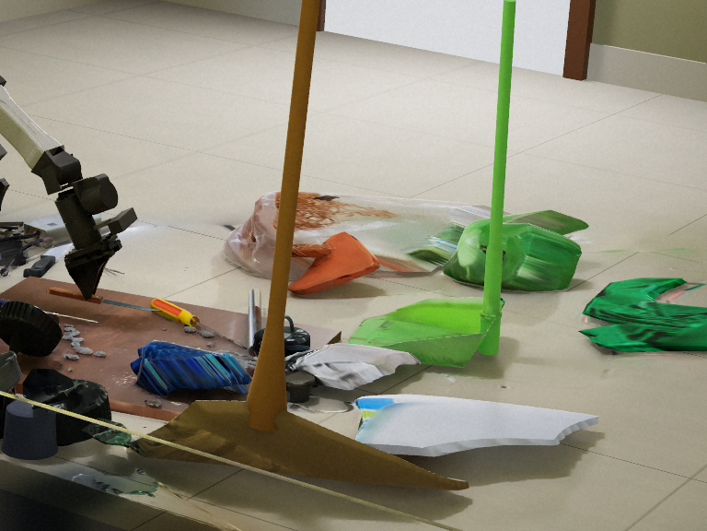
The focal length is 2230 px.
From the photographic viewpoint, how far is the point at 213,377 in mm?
4014

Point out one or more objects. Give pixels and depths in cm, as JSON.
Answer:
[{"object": "white bag", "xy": [446, 428], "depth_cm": 385.6}, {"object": "dark green crumpled sheet", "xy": [631, 335], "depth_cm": 458.2}, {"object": "green plastic bag", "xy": [537, 252], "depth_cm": 483.8}, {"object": "brown broom", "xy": [265, 424], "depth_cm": 362.7}, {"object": "wooden handled kitchen knife", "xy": [60, 290], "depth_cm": 441.0}, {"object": "green dustpan", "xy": [418, 323], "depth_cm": 458.3}]

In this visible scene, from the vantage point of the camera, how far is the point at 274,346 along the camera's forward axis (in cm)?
357.6

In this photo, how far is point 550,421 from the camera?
13.019ft

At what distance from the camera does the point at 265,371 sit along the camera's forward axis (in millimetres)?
3595

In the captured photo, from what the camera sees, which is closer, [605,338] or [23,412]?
[23,412]

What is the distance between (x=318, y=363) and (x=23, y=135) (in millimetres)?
744

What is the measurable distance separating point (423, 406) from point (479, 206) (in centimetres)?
125.2

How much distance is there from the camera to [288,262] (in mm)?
3511

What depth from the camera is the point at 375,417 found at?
12.874 ft

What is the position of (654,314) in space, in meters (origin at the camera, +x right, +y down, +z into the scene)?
(0.637, 0.104, 4.717)

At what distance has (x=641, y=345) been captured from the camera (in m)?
4.525

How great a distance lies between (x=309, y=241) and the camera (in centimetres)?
482.5

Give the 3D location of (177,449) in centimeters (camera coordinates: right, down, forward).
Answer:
(-29.5, 30.7, 373.3)

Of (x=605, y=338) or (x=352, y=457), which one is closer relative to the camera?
(x=352, y=457)

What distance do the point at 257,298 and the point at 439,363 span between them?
1.435ft

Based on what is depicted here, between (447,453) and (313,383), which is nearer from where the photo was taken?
(447,453)

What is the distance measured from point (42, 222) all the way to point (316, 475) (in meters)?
1.467
